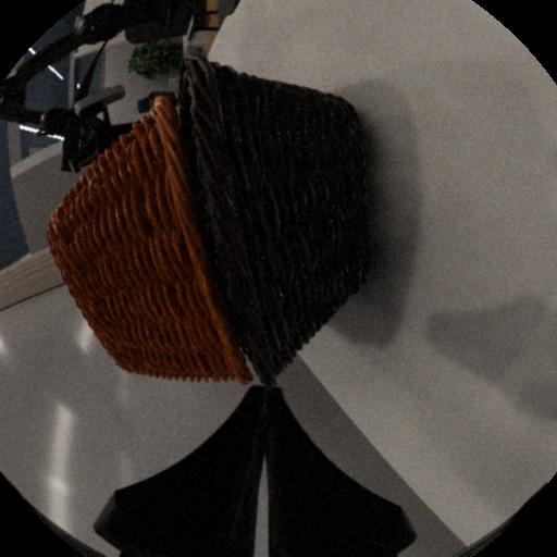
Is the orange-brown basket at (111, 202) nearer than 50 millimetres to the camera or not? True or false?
false
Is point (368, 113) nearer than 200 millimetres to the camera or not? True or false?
true
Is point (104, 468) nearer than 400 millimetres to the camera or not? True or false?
true
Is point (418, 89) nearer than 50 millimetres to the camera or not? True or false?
false
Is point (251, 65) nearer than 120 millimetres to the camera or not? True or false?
false
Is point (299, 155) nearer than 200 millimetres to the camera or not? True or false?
true
